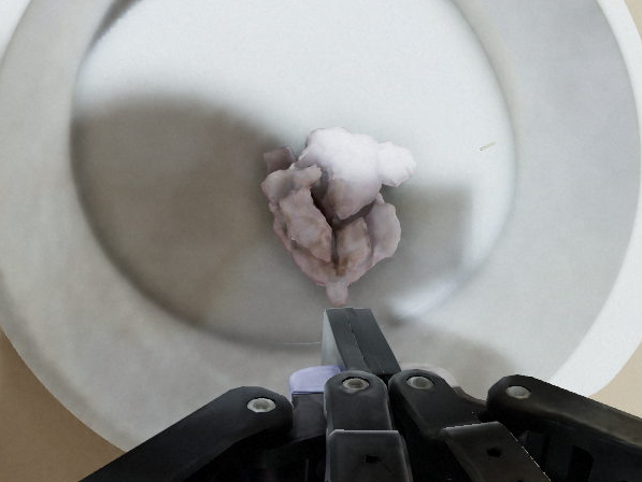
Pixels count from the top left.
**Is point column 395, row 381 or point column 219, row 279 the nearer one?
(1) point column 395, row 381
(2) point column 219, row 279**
1

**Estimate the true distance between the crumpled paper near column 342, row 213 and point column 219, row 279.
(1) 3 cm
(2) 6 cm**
2

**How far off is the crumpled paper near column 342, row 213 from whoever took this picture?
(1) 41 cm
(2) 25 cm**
2

